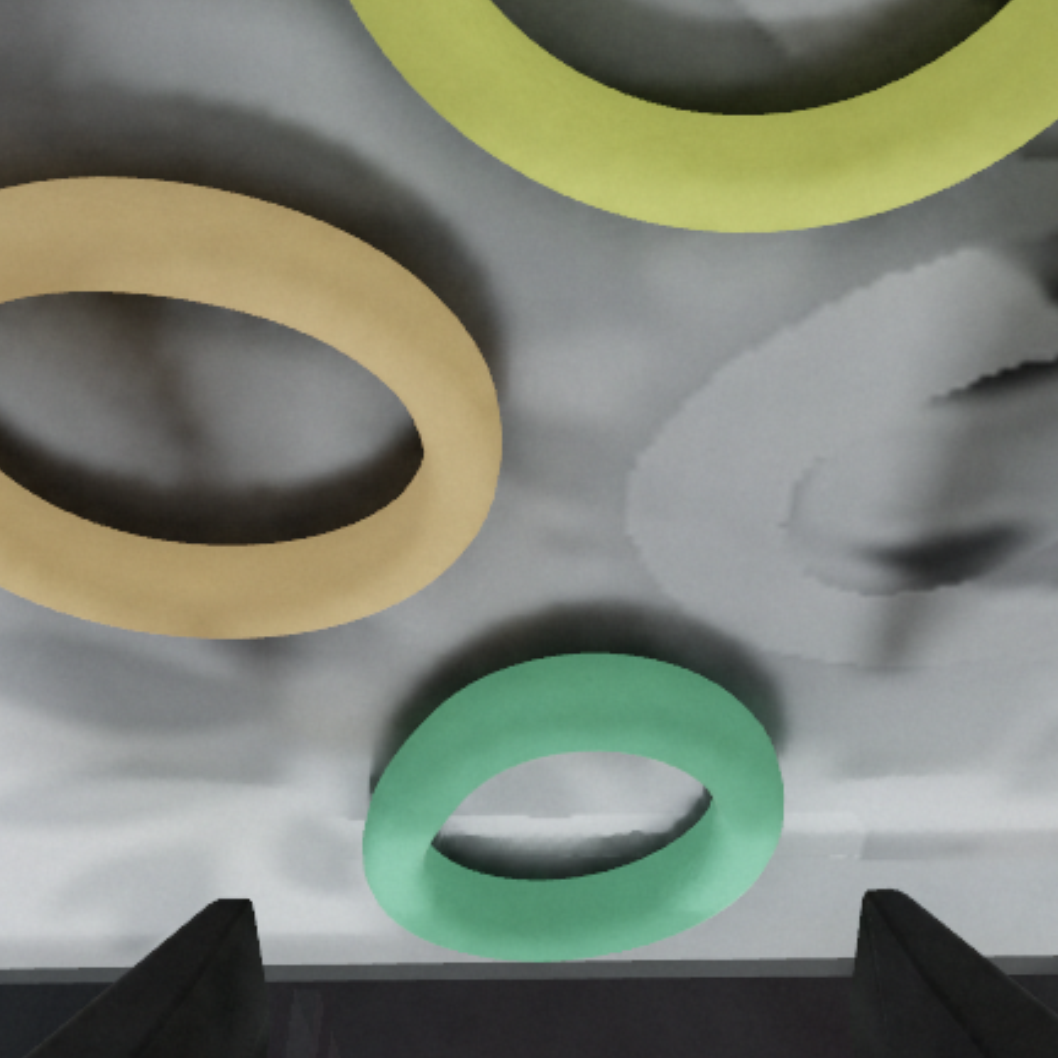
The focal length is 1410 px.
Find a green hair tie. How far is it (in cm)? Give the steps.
Position in the image: (723, 753)
Edges: (367, 808), (783, 808)
Apparent size = 783 - 367 = 416 px
Real size ≈ 3.6 cm
Depth = focal length · real size / apparent size = 1410 · 3.6 / 416 = 12.2 cm
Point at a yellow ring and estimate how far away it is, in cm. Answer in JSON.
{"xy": [843, 167], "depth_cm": 7.5}
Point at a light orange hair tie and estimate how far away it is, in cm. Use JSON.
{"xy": [348, 569], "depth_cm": 10.0}
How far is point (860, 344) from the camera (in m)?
0.093
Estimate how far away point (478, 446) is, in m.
0.089
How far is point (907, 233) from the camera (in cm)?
8.6
